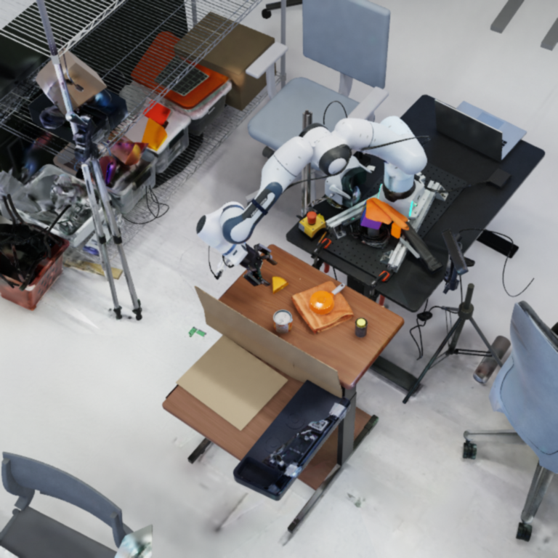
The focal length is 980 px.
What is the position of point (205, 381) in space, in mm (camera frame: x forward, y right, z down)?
(3522, -261, 365)

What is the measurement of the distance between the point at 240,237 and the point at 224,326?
41.9 cm

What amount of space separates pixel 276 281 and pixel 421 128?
1033 millimetres

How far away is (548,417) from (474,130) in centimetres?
123.0

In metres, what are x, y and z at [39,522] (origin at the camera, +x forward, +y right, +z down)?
(3.418, -0.831, 0.843)

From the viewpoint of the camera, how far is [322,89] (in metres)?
4.58

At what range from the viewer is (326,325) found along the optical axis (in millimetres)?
3492

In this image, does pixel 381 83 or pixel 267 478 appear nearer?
pixel 267 478

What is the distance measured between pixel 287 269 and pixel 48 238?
4.404 ft

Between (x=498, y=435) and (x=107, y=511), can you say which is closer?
(x=107, y=511)

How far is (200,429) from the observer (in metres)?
3.41

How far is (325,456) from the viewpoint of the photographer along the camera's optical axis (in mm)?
3963

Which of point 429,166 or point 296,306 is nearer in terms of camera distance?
point 296,306

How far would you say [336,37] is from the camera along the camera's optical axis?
437.1cm

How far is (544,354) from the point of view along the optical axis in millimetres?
3090

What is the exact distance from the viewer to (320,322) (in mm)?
3480

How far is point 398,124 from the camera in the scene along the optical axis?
3526mm
